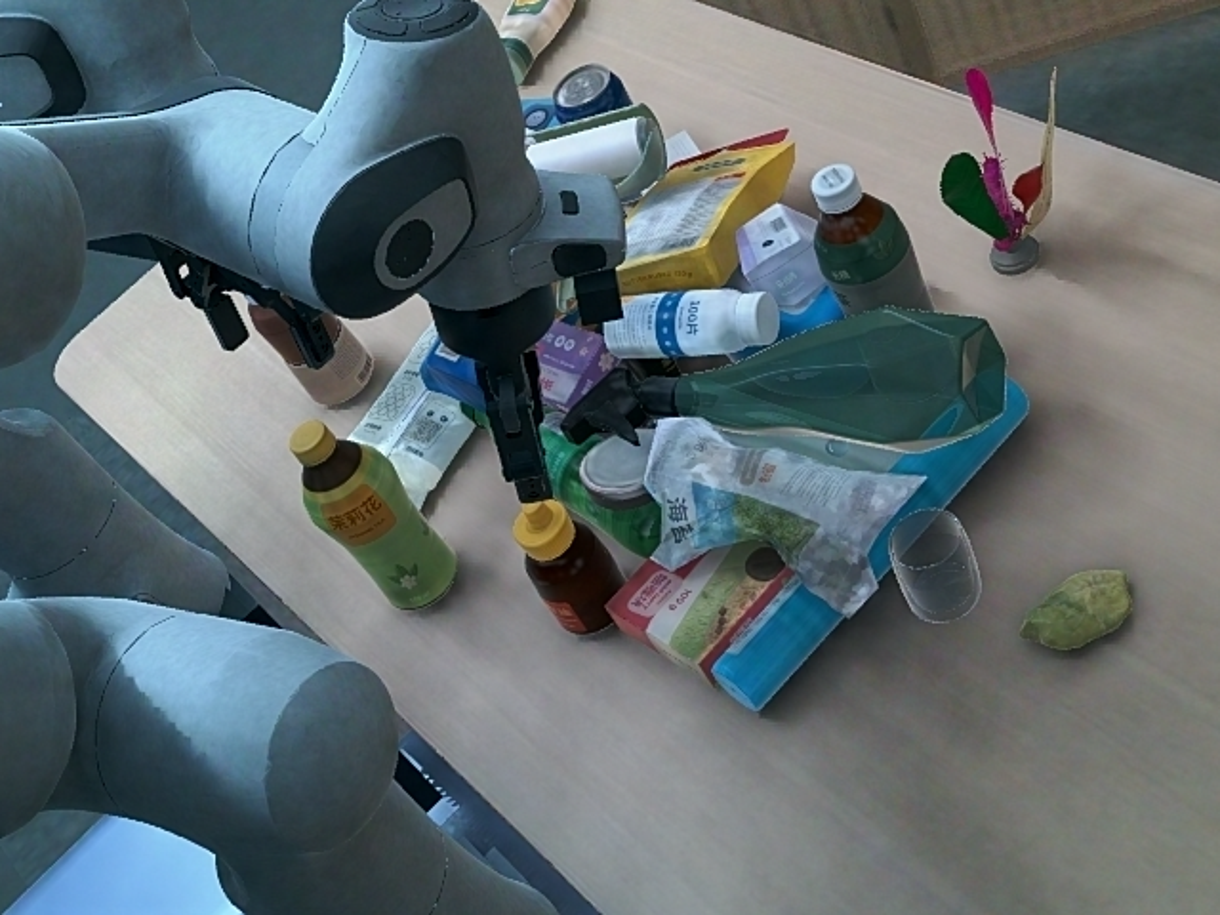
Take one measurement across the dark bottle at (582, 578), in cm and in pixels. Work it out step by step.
Physical size: about 6.0 cm
Endpoints: (545, 605), (613, 557)
Apparent size = sqrt((613 - 545)^2 + (605 - 557)^2) = 83 px
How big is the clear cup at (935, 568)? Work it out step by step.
Physical size: about 7.7 cm
Endpoints: (916, 510), (953, 620)
Apparent size = sqrt((953 - 916)^2 + (620 - 510)^2) = 116 px
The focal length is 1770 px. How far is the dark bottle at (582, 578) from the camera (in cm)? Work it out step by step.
Depth = focal length * physical size / apparent size = 1770 * 6.0 / 83 = 128.0 cm
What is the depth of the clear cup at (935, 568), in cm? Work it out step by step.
Depth = focal length * physical size / apparent size = 1770 * 7.7 / 116 = 117.5 cm
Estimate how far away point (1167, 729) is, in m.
1.062
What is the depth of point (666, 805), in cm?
117.4
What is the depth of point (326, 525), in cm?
129.6
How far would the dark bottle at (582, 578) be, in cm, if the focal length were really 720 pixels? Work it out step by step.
Depth = focal length * physical size / apparent size = 720 * 6.0 / 83 = 52.0 cm
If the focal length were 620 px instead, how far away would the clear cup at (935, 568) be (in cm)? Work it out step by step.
Depth = focal length * physical size / apparent size = 620 * 7.7 / 116 = 41.2 cm
